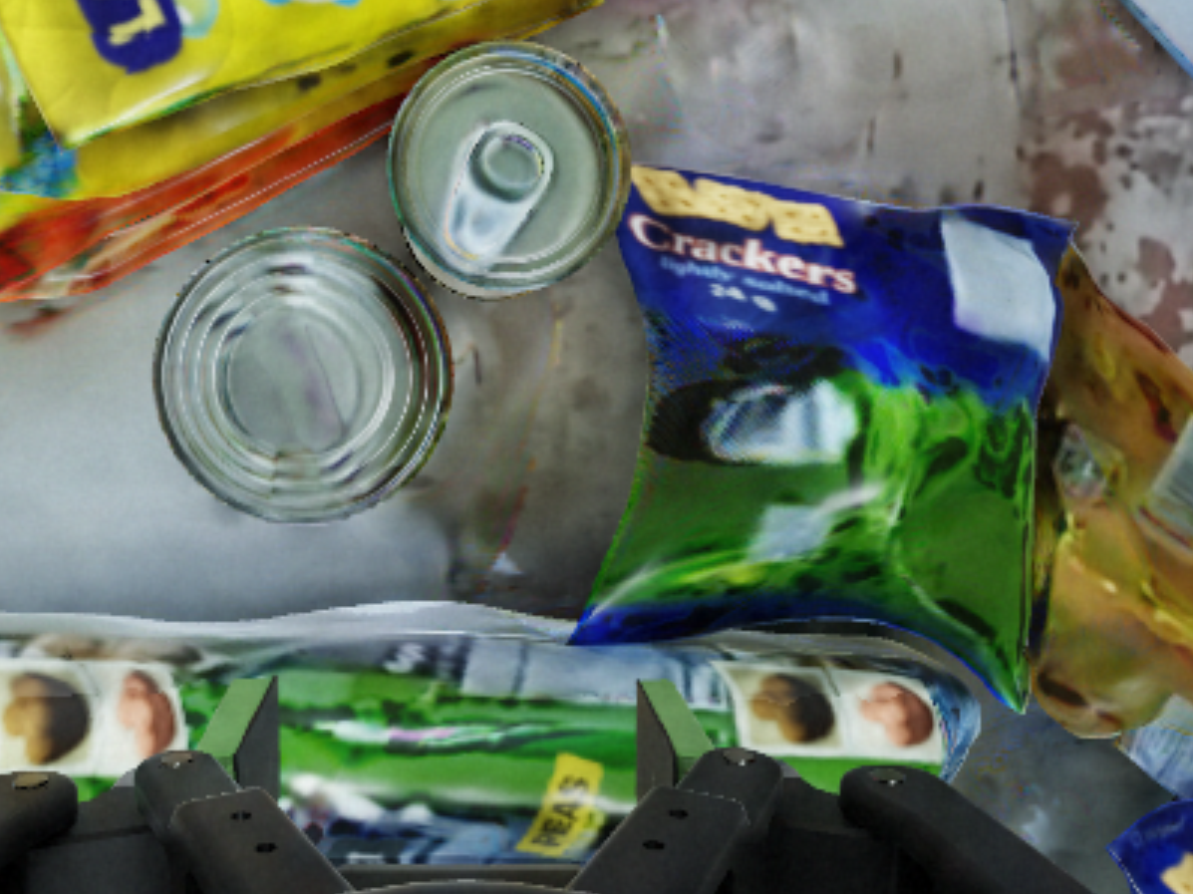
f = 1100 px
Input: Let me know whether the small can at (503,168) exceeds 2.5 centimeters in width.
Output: yes
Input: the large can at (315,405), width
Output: Maybe 7.3 centimeters.
